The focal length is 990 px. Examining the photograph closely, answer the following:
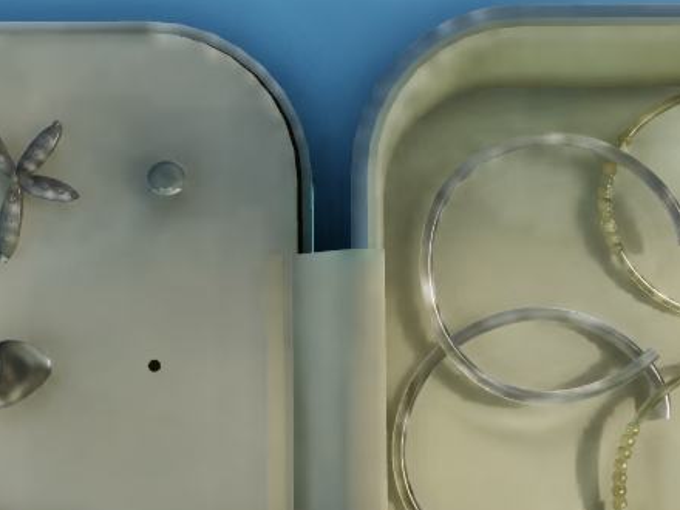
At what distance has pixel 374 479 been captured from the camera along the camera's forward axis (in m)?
0.138

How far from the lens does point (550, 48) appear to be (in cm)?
15.4

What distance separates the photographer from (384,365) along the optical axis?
5.57 inches

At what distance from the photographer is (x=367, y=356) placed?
5.53 inches

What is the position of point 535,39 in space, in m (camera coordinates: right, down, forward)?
(0.029, -0.032, 0.150)

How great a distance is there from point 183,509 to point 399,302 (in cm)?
4.9

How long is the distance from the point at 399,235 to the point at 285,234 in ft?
0.086

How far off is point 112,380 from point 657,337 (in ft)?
0.294

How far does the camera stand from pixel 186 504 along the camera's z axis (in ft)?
0.476

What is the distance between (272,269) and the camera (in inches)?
5.86

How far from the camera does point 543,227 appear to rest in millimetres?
168

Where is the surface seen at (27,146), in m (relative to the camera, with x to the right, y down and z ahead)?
(-0.047, -0.016, 0.152)

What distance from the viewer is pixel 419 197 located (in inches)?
6.66

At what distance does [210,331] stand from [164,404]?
0.50 inches
